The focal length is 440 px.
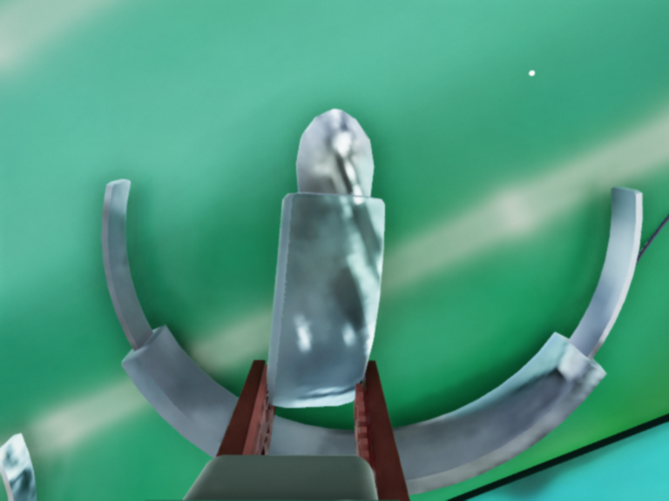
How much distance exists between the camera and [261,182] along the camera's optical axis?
148 millimetres

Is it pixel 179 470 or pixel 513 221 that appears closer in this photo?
pixel 513 221

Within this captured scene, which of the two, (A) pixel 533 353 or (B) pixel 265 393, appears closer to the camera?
(B) pixel 265 393

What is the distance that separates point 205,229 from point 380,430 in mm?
88

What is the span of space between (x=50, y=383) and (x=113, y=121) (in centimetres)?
10.6

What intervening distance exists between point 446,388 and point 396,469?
0.254 feet

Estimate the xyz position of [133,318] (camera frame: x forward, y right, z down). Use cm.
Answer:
(14.7, -6.8, 2.3)

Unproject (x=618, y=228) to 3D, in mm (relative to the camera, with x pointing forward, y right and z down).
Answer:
(143, 93, -7)

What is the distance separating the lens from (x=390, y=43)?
0.135m

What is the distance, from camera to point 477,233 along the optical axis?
0.505 feet

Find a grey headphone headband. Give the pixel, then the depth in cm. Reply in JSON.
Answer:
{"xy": [569, 362], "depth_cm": 14.9}

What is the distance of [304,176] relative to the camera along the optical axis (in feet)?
0.370

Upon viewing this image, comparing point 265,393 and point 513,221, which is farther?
point 513,221

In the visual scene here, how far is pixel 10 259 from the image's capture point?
0.510 feet

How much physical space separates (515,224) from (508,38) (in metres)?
0.060

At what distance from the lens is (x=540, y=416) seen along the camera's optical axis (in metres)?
0.147

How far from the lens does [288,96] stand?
139 millimetres

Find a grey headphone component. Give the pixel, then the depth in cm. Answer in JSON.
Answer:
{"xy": [320, 281], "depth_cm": 11.5}

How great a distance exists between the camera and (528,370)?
0.538ft
